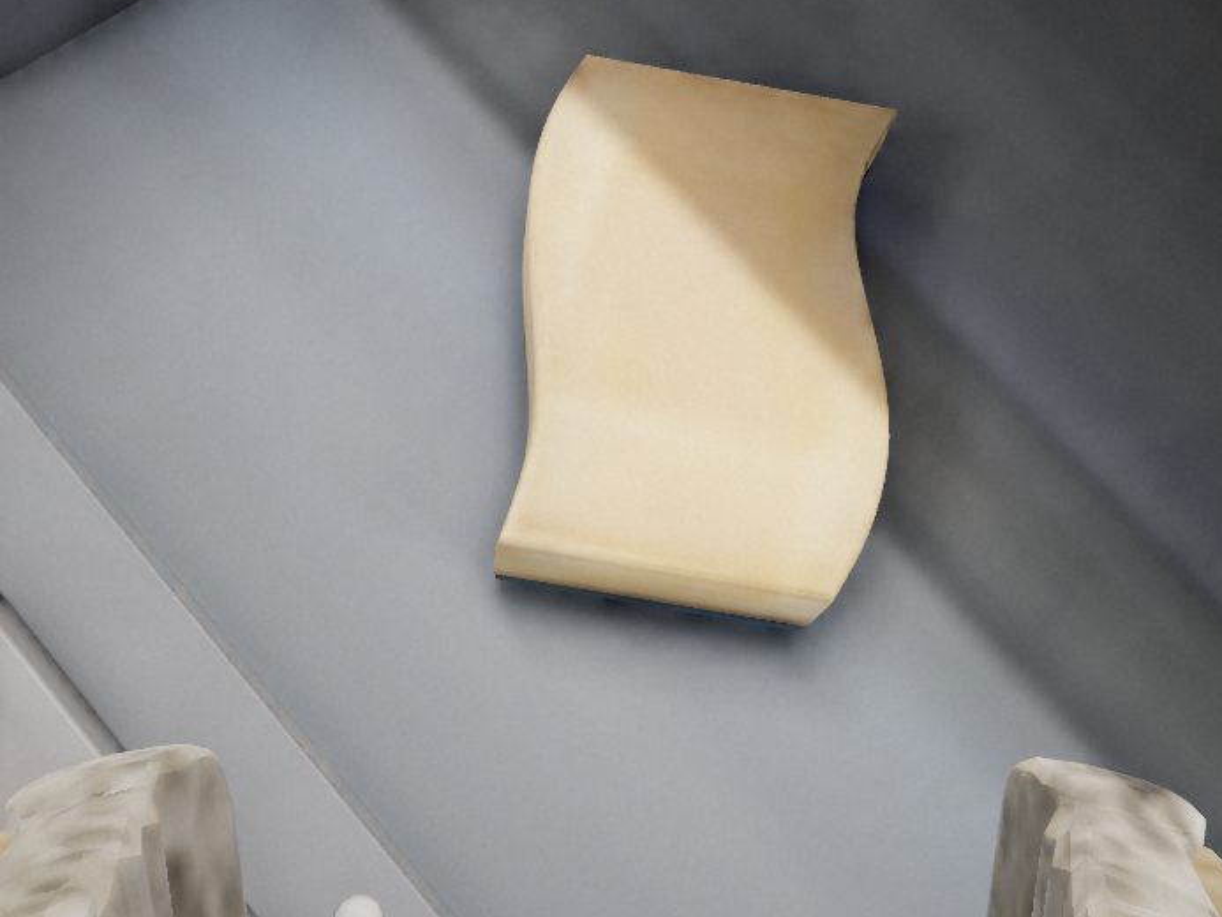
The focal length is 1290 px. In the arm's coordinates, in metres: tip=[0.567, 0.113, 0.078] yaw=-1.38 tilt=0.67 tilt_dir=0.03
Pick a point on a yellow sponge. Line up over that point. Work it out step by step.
Yellow sponge: at (716, 295)
Going straight down, the gripper lands at: (556, 876)
Gap right in the image ≈ 0.029 m
Gap up in the image ≈ 0.114 m
Image right, in the arm's axes = (cos(yaw), sin(yaw)) = (cos(-1.38), sin(-1.38)) = (0.190, -0.982)
Image up, in the arm's axes = (-sin(yaw), cos(yaw)) = (0.982, 0.190)
Move = gap right × image right + gap up × image up = 0.029 × (0.190, -0.982) + 0.114 × (0.982, 0.190) = (0.117, -0.007) m
New position = tip + move = (0.567, 0.113) + (0.117, -0.007) = (0.684, 0.106) m
Distance to move = √(0.117² + (-0.007)²) = 0.117 m
Lined up to begin with (within 0.02 m)? 0.117 ≥ 0.02, so no
